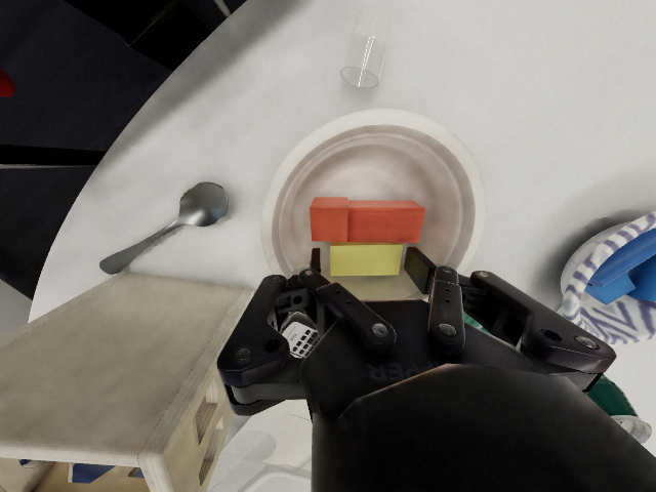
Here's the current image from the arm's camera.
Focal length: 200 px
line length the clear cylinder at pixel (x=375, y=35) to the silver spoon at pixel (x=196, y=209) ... 19.3 centimetres.
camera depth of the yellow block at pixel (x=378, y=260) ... 16.8 centimetres.
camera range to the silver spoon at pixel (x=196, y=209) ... 18.9 centimetres.
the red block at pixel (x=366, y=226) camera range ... 16.1 centimetres.
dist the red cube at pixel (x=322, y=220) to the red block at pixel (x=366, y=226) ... 3.6 centimetres.
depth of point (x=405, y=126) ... 11.3 centimetres.
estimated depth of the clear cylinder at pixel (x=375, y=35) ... 12.3 centimetres.
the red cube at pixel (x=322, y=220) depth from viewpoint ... 15.6 centimetres.
